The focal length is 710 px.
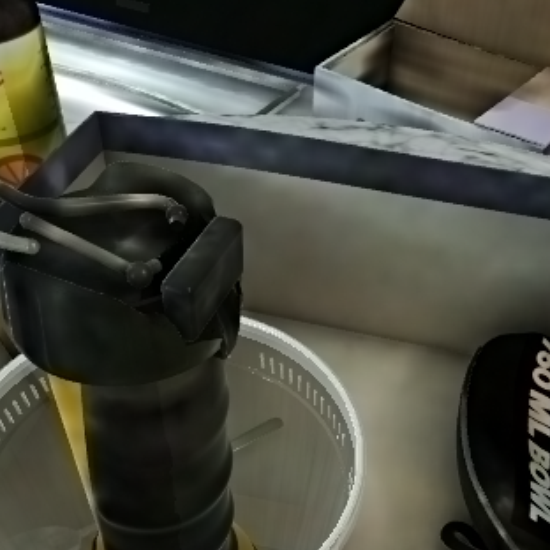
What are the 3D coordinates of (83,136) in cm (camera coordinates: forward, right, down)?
(39.0, -9.8, -6.7)

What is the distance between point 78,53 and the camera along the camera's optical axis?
1121 mm

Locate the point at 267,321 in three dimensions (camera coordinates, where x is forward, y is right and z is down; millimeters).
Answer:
(444, -5, 32)

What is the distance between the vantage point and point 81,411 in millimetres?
161

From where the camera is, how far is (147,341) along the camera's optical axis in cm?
14.2

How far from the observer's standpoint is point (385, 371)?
16.17 inches

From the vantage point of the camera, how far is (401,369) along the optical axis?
0.412m

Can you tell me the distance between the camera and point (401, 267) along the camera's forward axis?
0.404 m

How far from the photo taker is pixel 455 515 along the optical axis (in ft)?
1.086

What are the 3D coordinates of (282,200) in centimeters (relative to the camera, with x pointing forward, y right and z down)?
(40.3, 0.4, -3.7)

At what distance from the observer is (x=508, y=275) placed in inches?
15.26

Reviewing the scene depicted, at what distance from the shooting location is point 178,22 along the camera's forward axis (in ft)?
3.315
